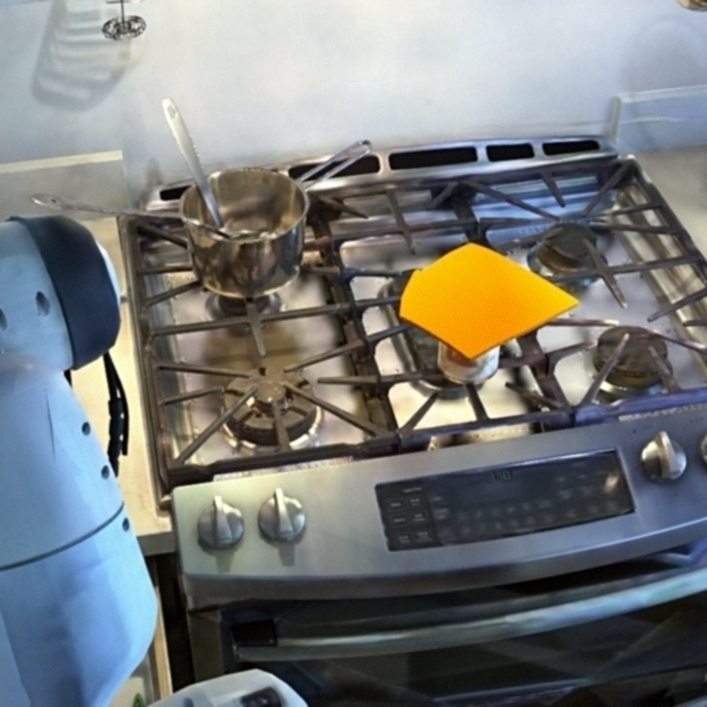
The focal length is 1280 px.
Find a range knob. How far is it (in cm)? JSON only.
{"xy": [655, 460], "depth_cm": 148.5}
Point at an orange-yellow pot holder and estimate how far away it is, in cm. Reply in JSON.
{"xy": [459, 307], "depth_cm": 149.7}
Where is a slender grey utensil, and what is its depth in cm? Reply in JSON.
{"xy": [47, 198], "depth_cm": 160.2}
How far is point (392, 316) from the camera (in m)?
1.77
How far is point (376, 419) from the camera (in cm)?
156.8
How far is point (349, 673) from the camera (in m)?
1.64
